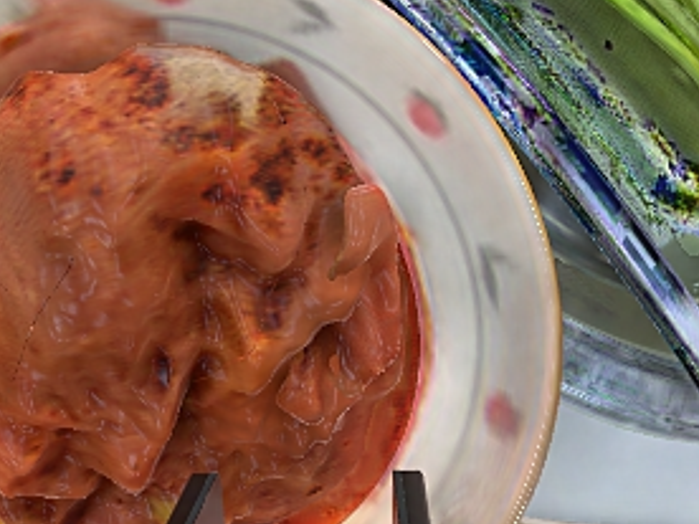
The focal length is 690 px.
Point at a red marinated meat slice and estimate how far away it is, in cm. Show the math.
Location: (365, 350)
Edges: (320, 422), (392, 213)
Size in the image = sqrt((392 - 320)^2 + (422 - 213)^2) = 221 px
Physical size ≈ 6.1 cm
Distance = focal length * physical size / size in the image = 690 * 6.1 / 221 = 19.0 cm
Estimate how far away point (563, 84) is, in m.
0.234
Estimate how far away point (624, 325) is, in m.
0.238
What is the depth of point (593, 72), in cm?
23.2
